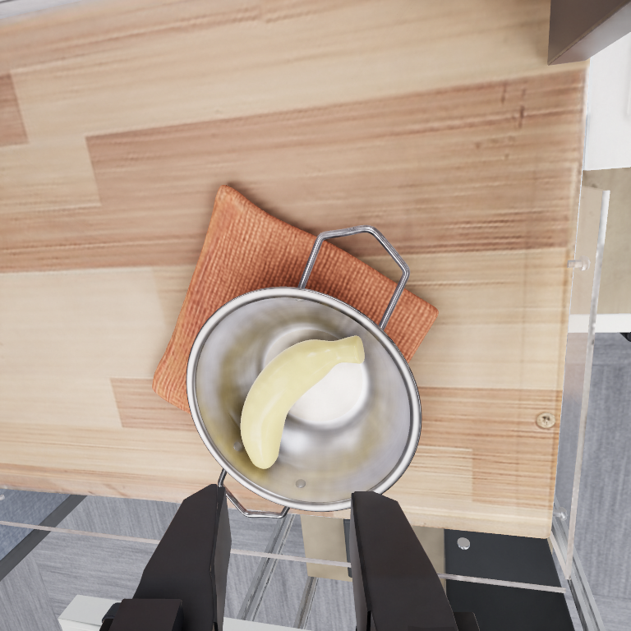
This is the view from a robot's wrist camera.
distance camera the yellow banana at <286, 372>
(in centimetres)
18.9 centimetres.
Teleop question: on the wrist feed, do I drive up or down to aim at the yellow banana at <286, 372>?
Up.
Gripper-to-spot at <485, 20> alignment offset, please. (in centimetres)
6.6 centimetres right / 14.5 centimetres up.
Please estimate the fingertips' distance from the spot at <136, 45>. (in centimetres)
19.2 centimetres.
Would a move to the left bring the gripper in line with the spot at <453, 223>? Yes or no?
No.
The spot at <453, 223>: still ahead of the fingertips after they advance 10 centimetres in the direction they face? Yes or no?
No.
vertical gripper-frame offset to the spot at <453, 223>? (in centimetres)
7.5 centimetres up.
